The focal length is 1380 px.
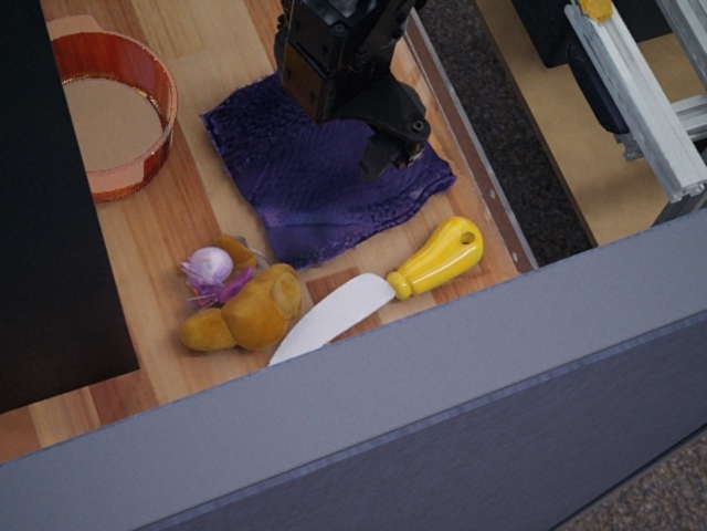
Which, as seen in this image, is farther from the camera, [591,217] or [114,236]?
[591,217]

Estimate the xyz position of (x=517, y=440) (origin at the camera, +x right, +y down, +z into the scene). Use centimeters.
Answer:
(6.4, 6.8, 53.3)

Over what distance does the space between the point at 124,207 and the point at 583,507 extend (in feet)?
1.549

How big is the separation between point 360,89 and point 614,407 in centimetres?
18.8

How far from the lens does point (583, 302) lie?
43.8 centimetres

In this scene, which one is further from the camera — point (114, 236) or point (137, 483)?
point (114, 236)

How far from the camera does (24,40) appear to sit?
39.6 centimetres

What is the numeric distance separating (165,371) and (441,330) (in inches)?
10.77

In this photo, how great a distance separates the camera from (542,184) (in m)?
1.351

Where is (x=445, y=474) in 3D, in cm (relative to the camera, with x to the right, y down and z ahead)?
(3.6, 8.1, 53.8)

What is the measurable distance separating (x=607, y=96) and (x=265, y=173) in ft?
0.692

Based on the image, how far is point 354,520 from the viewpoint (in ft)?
1.821

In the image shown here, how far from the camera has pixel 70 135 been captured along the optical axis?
0.451 m

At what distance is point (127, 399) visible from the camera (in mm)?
664

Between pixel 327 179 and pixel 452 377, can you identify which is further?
pixel 327 179

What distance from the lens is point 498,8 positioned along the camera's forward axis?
1.222 meters

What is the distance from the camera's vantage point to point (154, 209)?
27.85 inches
